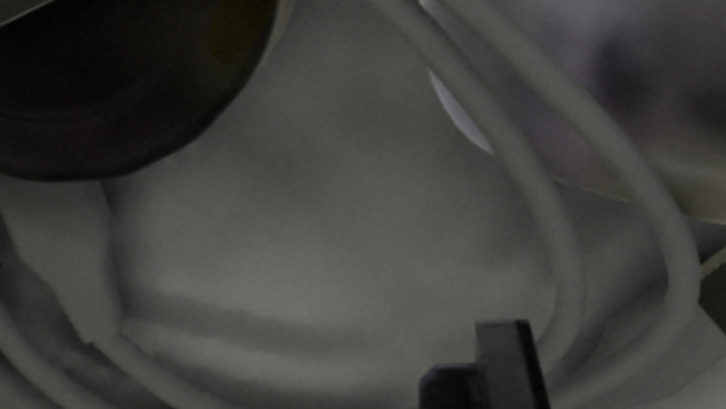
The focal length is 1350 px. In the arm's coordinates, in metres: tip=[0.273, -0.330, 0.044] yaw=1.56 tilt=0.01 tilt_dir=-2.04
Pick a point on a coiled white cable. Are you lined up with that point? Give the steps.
Coiled white cable: at (684, 341)
Spot straight below the gripper: (585, 216)
Gap right in the image ~ 0.015 m
Gap up in the image ~ -0.020 m
Image right, in the arm's axes = (cos(yaw), sin(yaw)) = (cos(1.56), sin(1.56)) = (0.011, 1.000)
Image up, in the arm's axes = (-sin(yaw), cos(yaw)) = (-1.000, 0.011)
Move = gap right * image right + gap up * image up = 0.015 * (0.011, 1.000) + (-0.020) * (-1.000, 0.011) = (0.020, 0.015) m
Goal = tip + move = (0.273, -0.330) + (0.020, 0.015) = (0.293, -0.315) m
Distance to move = sqrt(0.020**2 + 0.015**2) = 0.025 m
Lined up (within 0.02 m)? 0.025 >= 0.02, so no
